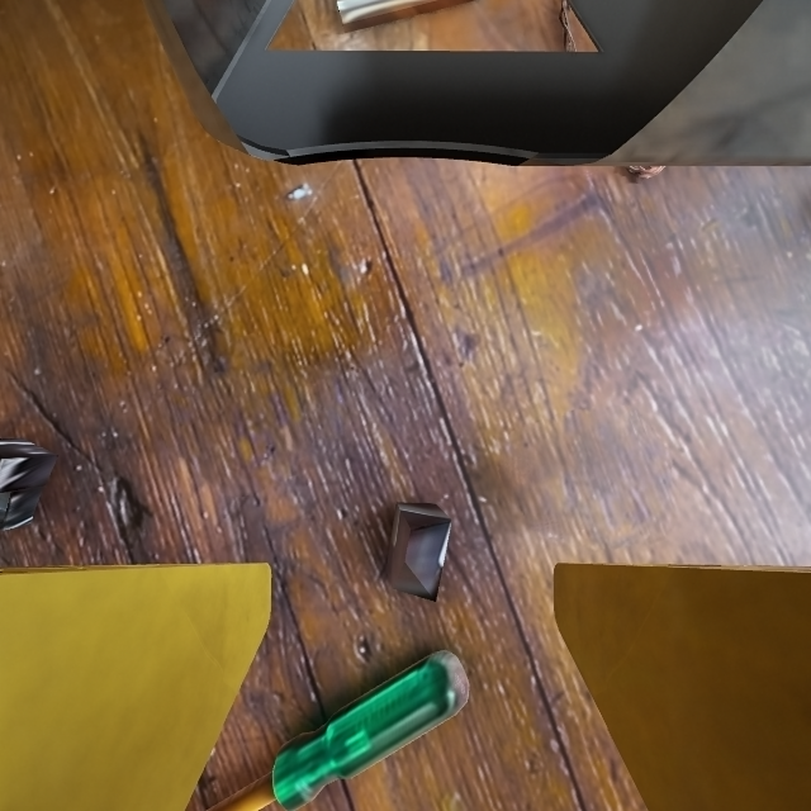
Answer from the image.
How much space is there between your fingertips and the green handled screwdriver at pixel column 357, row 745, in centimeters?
approx 7.4 cm
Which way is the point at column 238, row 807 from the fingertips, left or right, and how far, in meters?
Estimate: 0.059 m left.
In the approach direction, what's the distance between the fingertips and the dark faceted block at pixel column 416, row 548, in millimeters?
About 22 mm.
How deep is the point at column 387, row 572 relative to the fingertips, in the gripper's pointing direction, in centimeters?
About 4.6 cm.
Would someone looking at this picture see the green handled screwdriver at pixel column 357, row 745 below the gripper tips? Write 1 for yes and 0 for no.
1.
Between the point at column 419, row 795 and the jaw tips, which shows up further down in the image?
The point at column 419, row 795 is further down in the image.
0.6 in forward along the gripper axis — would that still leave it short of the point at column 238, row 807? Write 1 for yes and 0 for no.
1
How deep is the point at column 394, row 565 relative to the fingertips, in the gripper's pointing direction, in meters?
About 0.034 m.
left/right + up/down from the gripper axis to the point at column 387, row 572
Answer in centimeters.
It's 0.9 cm left and 1.5 cm down.
